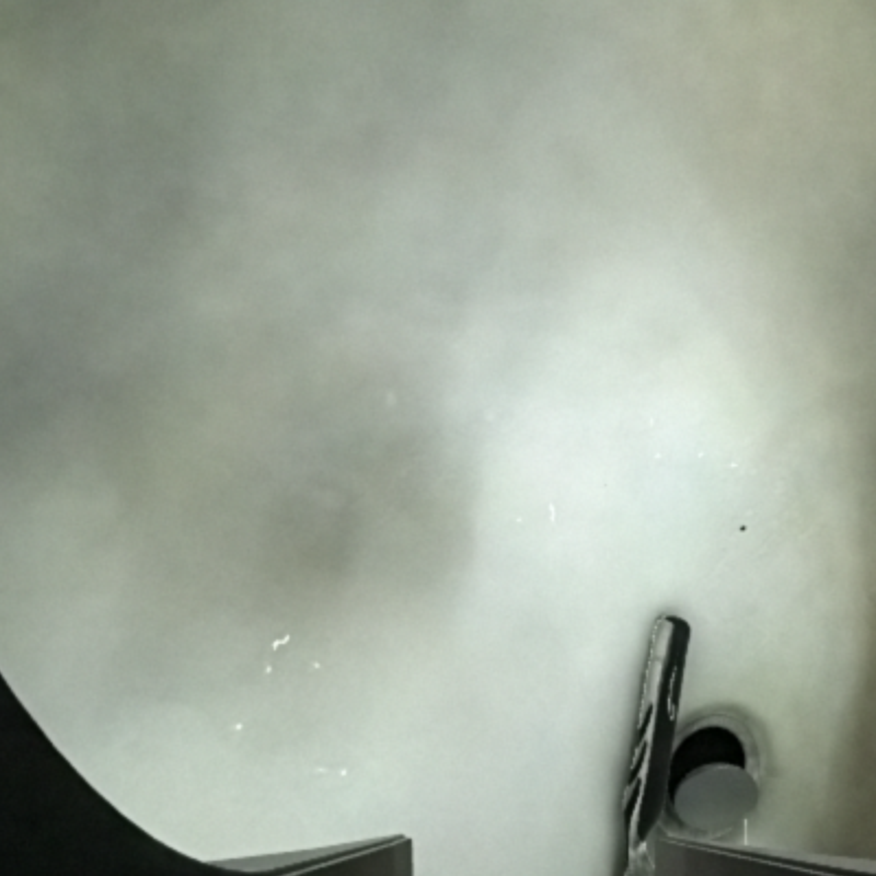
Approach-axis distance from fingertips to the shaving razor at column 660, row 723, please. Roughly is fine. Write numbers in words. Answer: Eleven centimetres.
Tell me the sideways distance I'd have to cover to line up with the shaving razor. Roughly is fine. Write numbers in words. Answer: Five centimetres to the right.
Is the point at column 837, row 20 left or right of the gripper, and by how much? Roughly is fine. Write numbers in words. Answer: Six centimetres to the right.
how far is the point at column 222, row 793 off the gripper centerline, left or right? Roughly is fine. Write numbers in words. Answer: Nine centimetres to the left.
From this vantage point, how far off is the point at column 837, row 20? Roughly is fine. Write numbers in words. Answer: Ten centimetres.
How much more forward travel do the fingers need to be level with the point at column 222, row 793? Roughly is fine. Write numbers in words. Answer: Eight centimetres.
